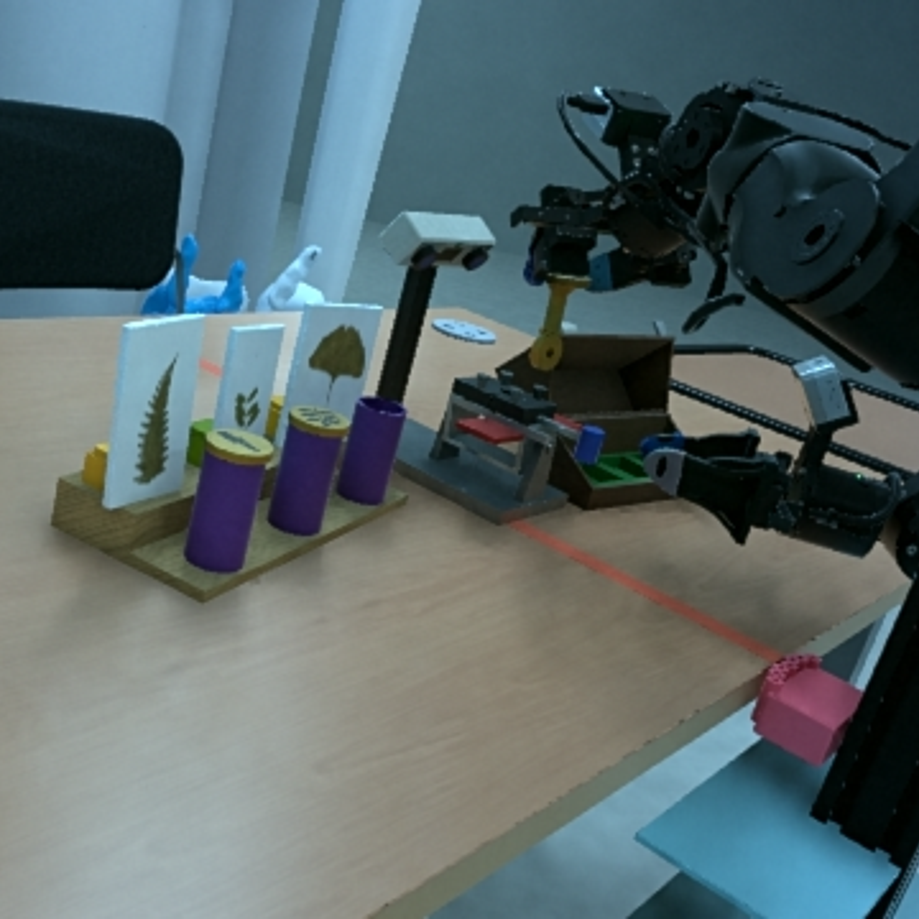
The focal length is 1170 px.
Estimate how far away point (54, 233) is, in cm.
165.3
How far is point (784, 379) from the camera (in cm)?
167.8
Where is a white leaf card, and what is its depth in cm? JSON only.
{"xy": [156, 386], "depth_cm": 66.6}
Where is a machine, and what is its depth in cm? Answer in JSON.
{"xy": [483, 486], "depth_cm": 90.6}
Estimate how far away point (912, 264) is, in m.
0.467
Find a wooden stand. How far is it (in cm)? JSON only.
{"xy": [266, 509], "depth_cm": 78.2}
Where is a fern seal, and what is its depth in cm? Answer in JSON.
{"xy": [238, 448], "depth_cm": 65.9}
